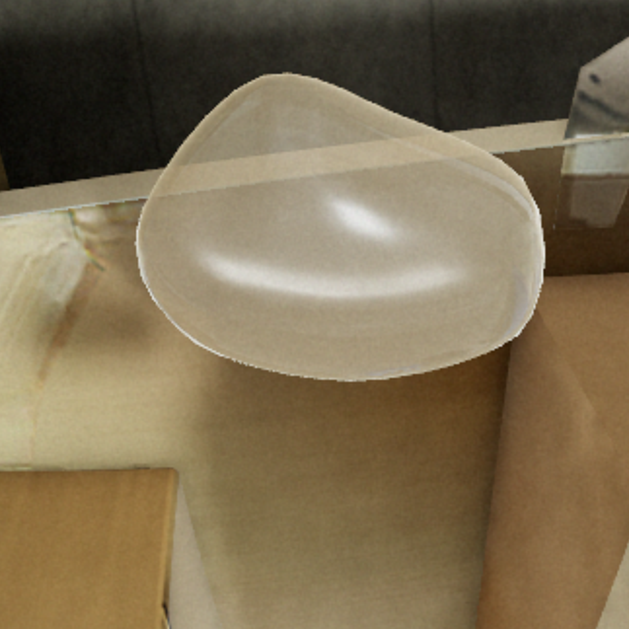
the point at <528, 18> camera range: 1011 millimeters
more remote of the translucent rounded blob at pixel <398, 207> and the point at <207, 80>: the point at <207, 80>
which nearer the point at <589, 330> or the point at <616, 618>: the point at <616, 618>
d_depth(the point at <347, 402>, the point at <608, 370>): 85 millimeters
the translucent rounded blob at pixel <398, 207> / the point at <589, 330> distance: 91 millimeters
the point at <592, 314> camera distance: 261 millimeters
